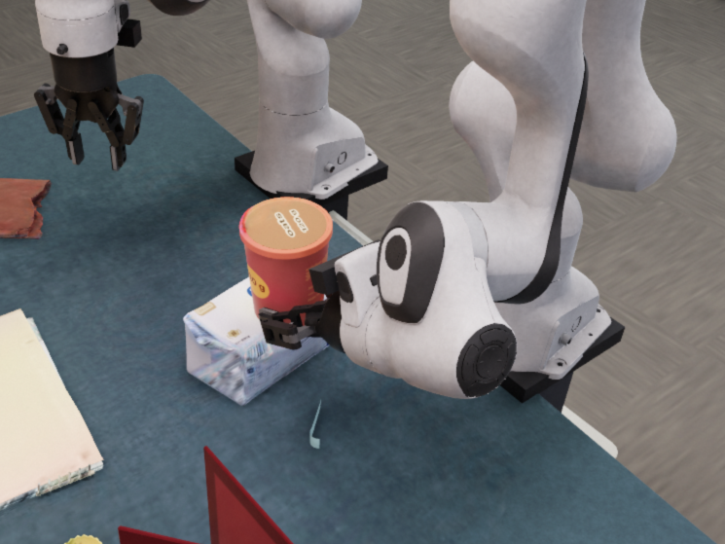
The camera is separated from pixel 62,393 by 110.5 centimeters.
In the comparison between pixel 553,262 and pixel 582,247, the closer to the camera is pixel 553,262.
For pixel 299,283 versus pixel 709,455, closer to the camera is pixel 299,283.
